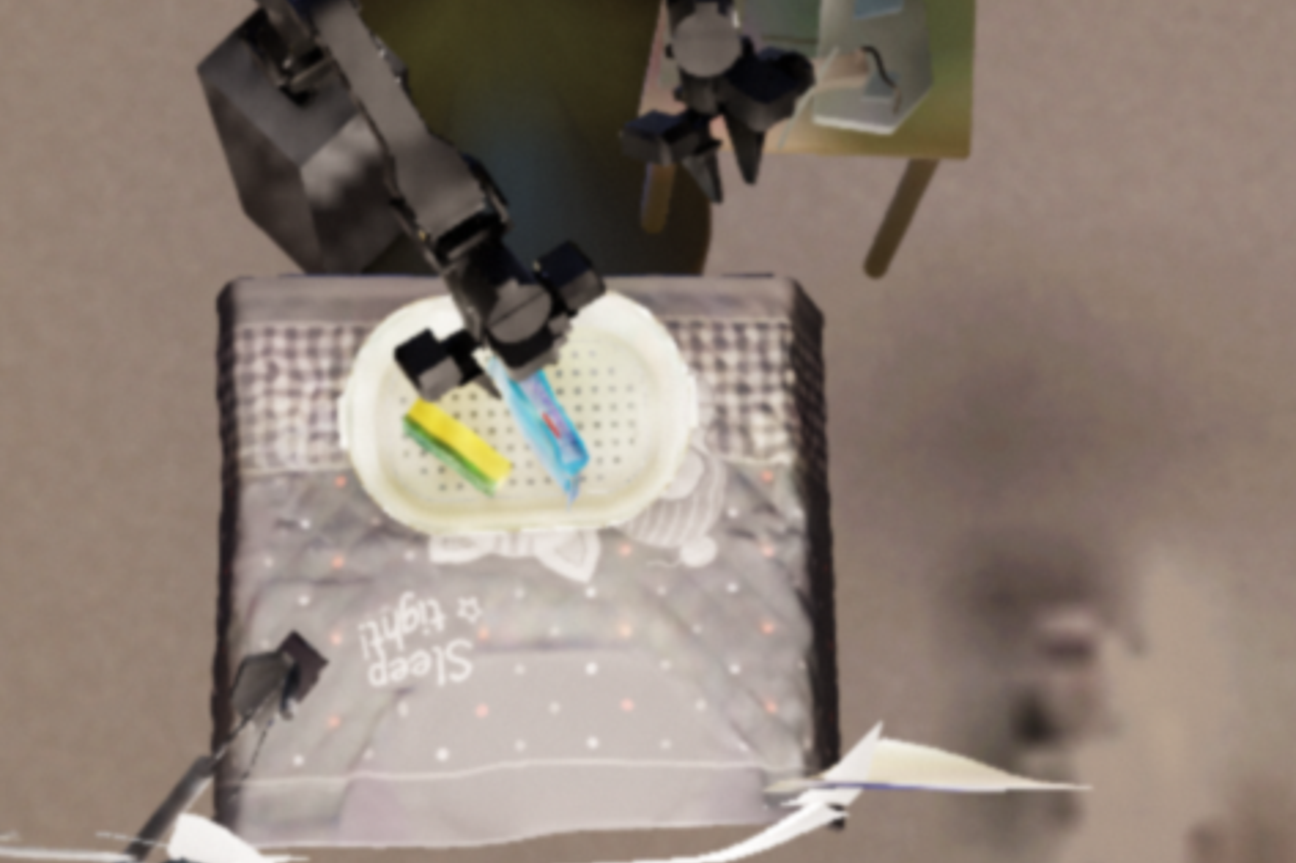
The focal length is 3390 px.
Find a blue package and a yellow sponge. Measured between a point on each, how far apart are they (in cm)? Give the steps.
Blue package: at (524, 398), depth ≈ 301.1 cm
Yellow sponge: at (467, 461), depth ≈ 300.6 cm
Difference in the image plane ≈ 7.6 cm
Depth difference = 301.1 - 300.6 = 0.5 cm
Distance = √(difference in the image plane² + depth difference²) = √(7.6² + 0.5²) = 7.6 cm
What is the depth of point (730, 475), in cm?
307.8
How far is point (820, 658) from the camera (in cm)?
308.6
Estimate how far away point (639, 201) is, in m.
3.723
